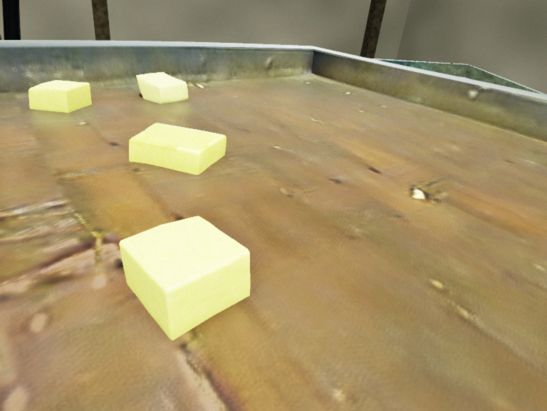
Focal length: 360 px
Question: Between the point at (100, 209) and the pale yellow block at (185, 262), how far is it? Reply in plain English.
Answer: Best guess: 8.4 cm.

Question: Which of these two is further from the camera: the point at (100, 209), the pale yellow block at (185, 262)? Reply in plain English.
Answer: The point at (100, 209), by depth.

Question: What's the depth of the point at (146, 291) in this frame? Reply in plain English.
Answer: Approximately 12.1 cm.

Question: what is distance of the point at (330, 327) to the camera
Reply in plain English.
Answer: Maybe 12.7 cm.

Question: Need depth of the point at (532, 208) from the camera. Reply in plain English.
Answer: Looks like 22.9 cm.

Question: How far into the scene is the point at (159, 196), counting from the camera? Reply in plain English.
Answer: About 19.4 cm from the camera.

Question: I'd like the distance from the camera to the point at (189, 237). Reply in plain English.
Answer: Depth: 13.2 cm.

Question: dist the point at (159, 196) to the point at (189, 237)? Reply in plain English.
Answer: About 7.1 cm apart.

